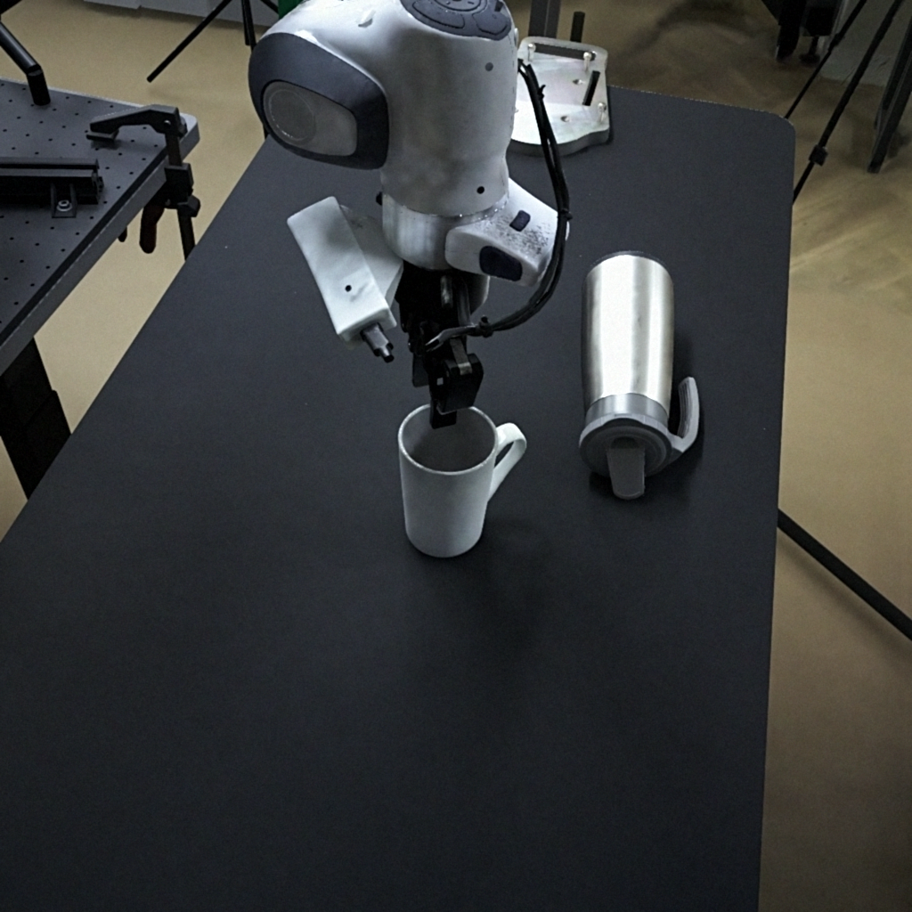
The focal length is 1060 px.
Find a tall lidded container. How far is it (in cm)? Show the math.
Pixel: (636, 375)
Opposite edges: (580, 339), (673, 339)
Size in the image = 673 - 580 = 93 px
Physical size: about 9.2 cm
Depth = focal length * physical size / size in the image = 1060 * 9.2 / 93 = 104.9 cm
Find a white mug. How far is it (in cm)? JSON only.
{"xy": [438, 513], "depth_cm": 90.2}
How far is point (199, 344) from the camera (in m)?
1.129
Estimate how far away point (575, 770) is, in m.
0.830
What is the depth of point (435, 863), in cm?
77.8
